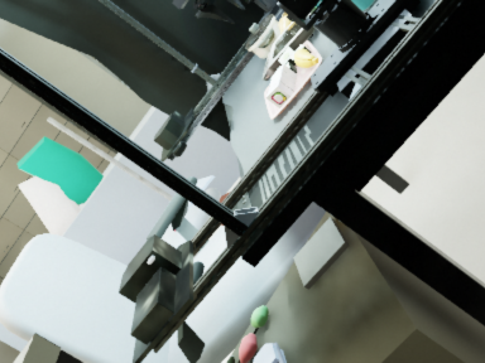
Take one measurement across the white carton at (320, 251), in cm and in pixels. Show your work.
Actual span ≈ 11.4 cm
Opposite edges: (299, 275), (340, 230)
Span in the image = √((340 − 299)² + (275 − 230)²) = 61 px
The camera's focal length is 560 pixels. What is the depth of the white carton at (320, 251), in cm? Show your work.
Distance from the camera = focal length × actual span / span in the image = 560 × 11.4 / 61 = 104.7 cm
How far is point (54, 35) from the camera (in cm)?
194.7
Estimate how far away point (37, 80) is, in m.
0.737
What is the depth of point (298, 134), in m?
0.932
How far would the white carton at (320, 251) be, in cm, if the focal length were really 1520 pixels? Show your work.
Distance from the camera = focal length × actual span / span in the image = 1520 × 11.4 / 61 = 284.1 cm
